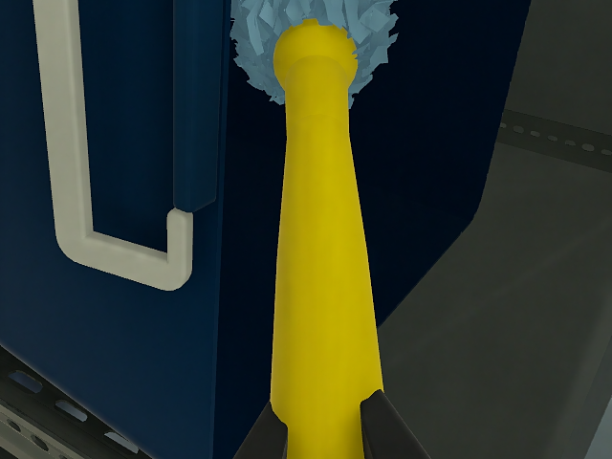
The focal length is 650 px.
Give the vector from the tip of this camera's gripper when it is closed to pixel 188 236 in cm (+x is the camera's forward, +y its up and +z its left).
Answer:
(9.4, 3.0, 4.0)

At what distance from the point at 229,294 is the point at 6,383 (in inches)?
5.50

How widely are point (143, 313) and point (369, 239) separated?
11.09 inches

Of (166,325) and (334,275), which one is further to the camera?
(166,325)

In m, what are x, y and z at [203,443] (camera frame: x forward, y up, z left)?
(0.261, -0.086, 0.041)

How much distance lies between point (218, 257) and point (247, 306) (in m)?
0.199

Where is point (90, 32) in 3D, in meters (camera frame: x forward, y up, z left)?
(0.213, 0.065, 0.071)

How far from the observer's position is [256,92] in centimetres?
63.4

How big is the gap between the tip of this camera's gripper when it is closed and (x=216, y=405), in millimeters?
239

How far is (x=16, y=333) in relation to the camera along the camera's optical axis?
31.9cm

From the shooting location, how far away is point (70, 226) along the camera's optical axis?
0.719 feet

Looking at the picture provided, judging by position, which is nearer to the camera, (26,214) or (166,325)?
(166,325)

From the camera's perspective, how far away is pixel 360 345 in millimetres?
105

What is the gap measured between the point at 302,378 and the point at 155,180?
137 millimetres

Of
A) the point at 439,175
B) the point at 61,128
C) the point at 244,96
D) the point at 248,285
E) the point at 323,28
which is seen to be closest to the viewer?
the point at 323,28

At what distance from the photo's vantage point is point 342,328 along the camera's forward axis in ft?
0.348

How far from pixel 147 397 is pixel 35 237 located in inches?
3.26

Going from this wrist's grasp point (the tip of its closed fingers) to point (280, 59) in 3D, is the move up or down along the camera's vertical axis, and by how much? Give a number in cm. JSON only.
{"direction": "up", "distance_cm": 7.8}

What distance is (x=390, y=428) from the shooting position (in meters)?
0.087

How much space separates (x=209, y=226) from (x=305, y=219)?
94mm

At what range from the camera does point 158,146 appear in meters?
0.214

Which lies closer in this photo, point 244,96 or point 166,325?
point 166,325

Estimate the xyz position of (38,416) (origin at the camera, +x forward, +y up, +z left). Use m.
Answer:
(0.359, -0.103, 0.147)

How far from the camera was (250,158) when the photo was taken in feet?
1.996

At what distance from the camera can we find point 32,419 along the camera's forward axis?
35.8 centimetres

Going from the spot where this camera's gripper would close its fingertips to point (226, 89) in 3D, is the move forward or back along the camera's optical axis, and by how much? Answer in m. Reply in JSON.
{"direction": "forward", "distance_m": 0.080}

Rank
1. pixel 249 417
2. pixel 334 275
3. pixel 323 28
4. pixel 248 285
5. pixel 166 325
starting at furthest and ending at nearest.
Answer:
pixel 248 285 > pixel 249 417 > pixel 166 325 > pixel 323 28 > pixel 334 275
